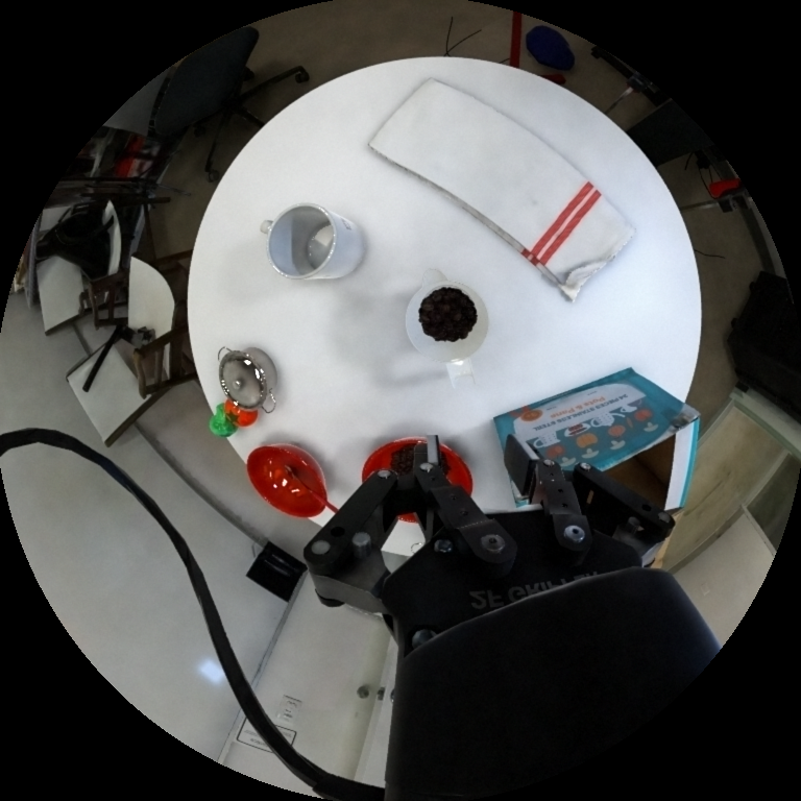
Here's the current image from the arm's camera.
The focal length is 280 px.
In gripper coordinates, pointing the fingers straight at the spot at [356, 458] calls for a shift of 13.2 centimeters left and 14.9 centimeters down.
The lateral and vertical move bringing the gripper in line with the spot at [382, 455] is 8.4 centimeters left and 12.2 centimeters down.
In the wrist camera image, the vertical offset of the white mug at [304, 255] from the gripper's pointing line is 16.5 centimeters up.
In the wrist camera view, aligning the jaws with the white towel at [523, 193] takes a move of 9.2 centimeters right and 23.9 centimeters up.
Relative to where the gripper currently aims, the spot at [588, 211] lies 18.1 centimeters right and 23.2 centimeters up.
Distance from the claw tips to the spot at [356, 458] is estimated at 32.0 centimeters.
